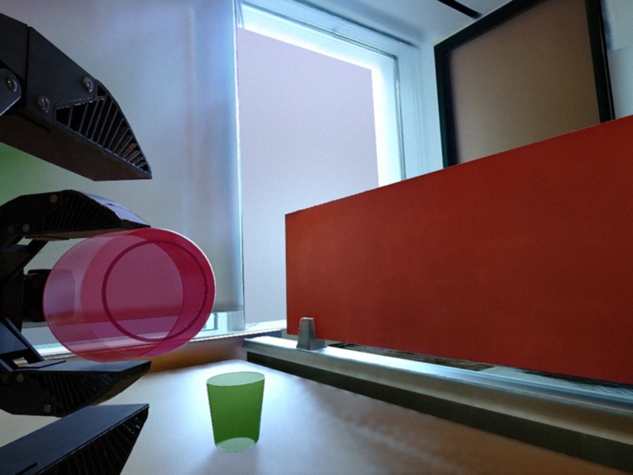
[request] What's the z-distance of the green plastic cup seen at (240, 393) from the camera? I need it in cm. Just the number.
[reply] 49.7
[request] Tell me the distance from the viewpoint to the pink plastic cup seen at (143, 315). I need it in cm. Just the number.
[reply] 17.1
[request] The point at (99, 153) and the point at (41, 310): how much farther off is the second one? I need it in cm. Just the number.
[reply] 20.6
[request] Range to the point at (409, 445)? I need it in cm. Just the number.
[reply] 50.2
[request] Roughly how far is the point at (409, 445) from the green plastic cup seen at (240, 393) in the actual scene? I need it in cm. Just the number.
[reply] 22.1
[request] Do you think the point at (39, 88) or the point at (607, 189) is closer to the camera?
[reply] point at (39, 88)
